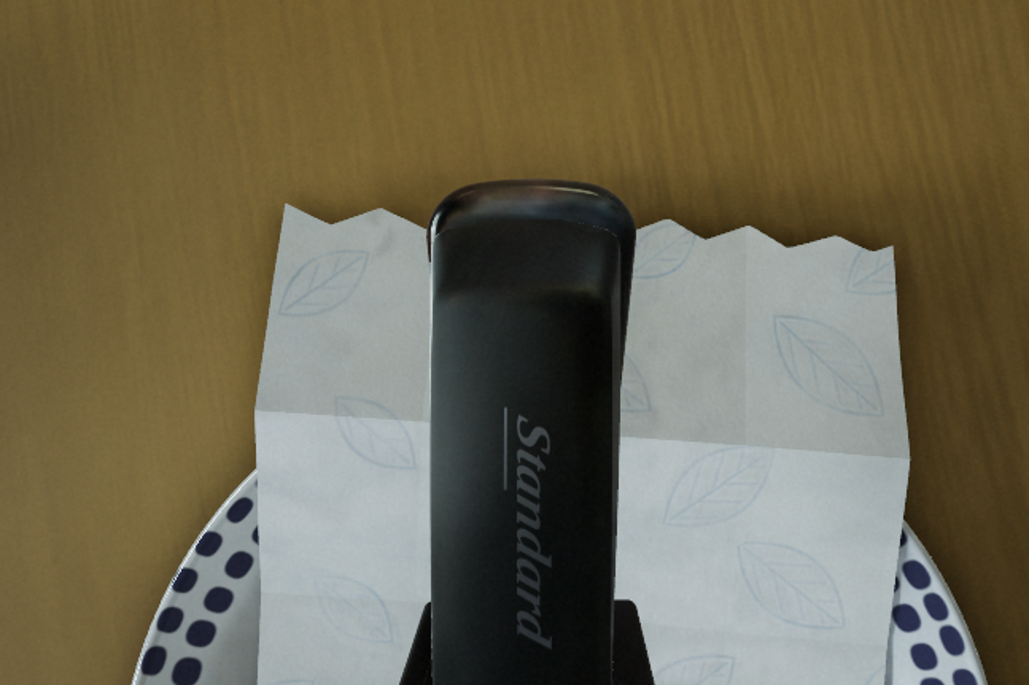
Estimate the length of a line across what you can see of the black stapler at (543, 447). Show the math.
Real size ~ 3.0 cm
Opposite edges: (429, 447), (620, 447)
Apparent size = 620 - 429 = 191 px
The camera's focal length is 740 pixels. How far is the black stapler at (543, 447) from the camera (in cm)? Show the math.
Depth = focal length * real size / apparent size = 740 * 3.0 / 191 = 11.6 cm
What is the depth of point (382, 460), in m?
0.222
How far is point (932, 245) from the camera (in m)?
0.241
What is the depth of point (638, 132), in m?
0.246
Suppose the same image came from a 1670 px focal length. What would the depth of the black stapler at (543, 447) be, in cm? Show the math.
Depth = focal length * real size / apparent size = 1670 * 3.0 / 191 = 26.2 cm
